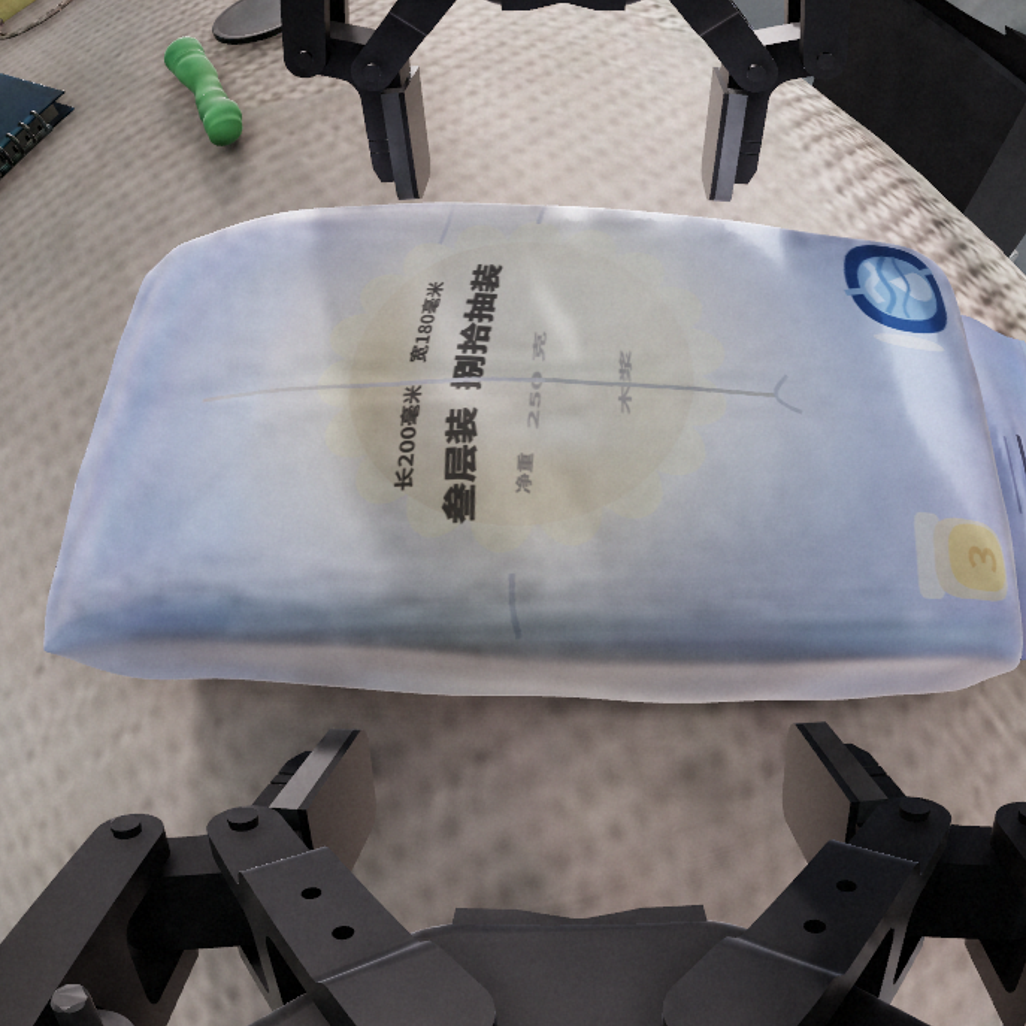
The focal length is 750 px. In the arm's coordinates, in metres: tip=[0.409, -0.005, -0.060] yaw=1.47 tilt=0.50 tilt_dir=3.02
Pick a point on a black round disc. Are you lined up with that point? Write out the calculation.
Black round disc: at (233, 29)
Spot straight below the gripper: (577, 769)
Error right in the picture ≈ -0.172 m
Error up in the picture ≈ 0.341 m
Picture right, in the arm's axes = (cos(yaw), sin(yaw)) = (cos(1.47), sin(1.47)) = (0.101, 0.995)
Picture up, in the arm's axes = (-sin(yaw), cos(yaw)) = (-0.995, 0.101)
Move = error right * picture right + error up * picture up = -0.172 * (0.101, 0.995) + 0.341 * (-0.995, 0.101) = (-0.357, -0.137) m
New position = tip + move = (0.409, -0.005) + (-0.357, -0.137) = (0.052, -0.142) m
Length of the move = sqrt((-0.357)^2 + (-0.137)^2) = 0.382 m
Lined up (within 0.02 m)? 0.382 >= 0.02, so no
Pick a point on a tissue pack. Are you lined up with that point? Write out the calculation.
Tissue pack: at (536, 363)
Spot straight below the gripper: (577, 769)
Error right in the picture ≈ -0.008 m
Error up in the picture ≈ 0.075 m
Picture right, in the arm's axes = (cos(yaw), sin(yaw)) = (cos(1.47), sin(1.47)) = (0.101, 0.995)
Picture up, in the arm's axes = (-sin(yaw), cos(yaw)) = (-0.995, 0.101)
Move = error right * picture right + error up * picture up = -0.008 * (0.101, 0.995) + 0.075 * (-0.995, 0.101) = (-0.075, 0.000) m
New position = tip + move = (0.409, -0.005) + (-0.075, 0.000) = (0.334, -0.005) m
Length of the move = sqrt((-0.075)^2 + 0.000^2) = 0.075 m
Lined up (within 0.02 m)? 0.075 >= 0.02, so no
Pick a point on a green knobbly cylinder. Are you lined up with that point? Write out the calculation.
Green knobbly cylinder: at (218, 108)
Spot straight below the gripper: (577, 769)
Error right in the picture ≈ -0.147 m
Error up in the picture ≈ 0.249 m
Picture right, in the arm's axes = (cos(yaw), sin(yaw)) = (cos(1.47), sin(1.47)) = (0.101, 0.995)
Picture up, in the arm's axes = (-sin(yaw), cos(yaw)) = (-0.995, 0.101)
Move = error right * picture right + error up * picture up = -0.147 * (0.101, 0.995) + 0.249 * (-0.995, 0.101) = (-0.263, -0.121) m
New position = tip + move = (0.409, -0.005) + (-0.263, -0.121) = (0.146, -0.126) m
Length of the move = sqrt((-0.263)^2 + (-0.121)^2) = 0.289 m
Lined up (within 0.02 m)? 0.289 >= 0.02, so no
